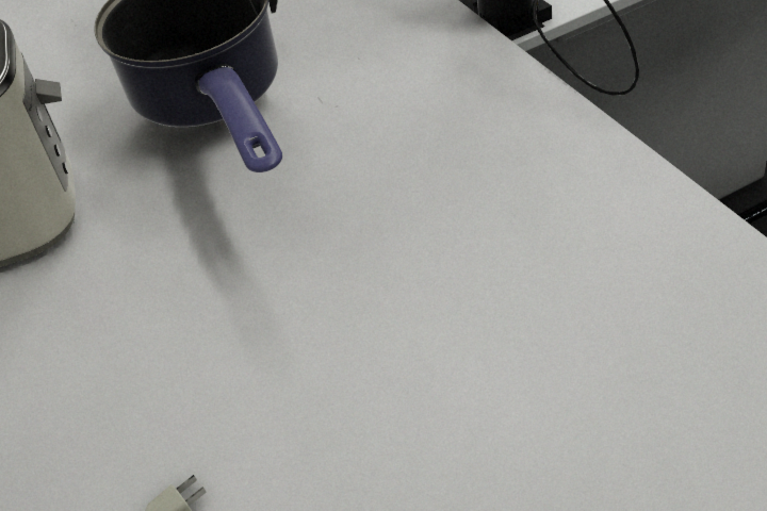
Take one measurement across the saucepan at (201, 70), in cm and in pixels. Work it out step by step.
Actual span ≈ 15.6 cm
Edge pixels: (120, 82), (277, 59)
Apparent span = √((277 − 120)² + (82 − 59)²) = 159 px
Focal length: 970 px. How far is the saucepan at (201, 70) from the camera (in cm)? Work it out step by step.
Depth = focal length × actual span / apparent span = 970 × 15.6 / 159 = 95.2 cm
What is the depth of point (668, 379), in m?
0.687
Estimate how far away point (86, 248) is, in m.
0.894
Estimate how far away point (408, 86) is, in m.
1.000
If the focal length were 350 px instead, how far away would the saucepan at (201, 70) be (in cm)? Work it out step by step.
Depth = focal length × actual span / apparent span = 350 × 15.6 / 159 = 34.3 cm
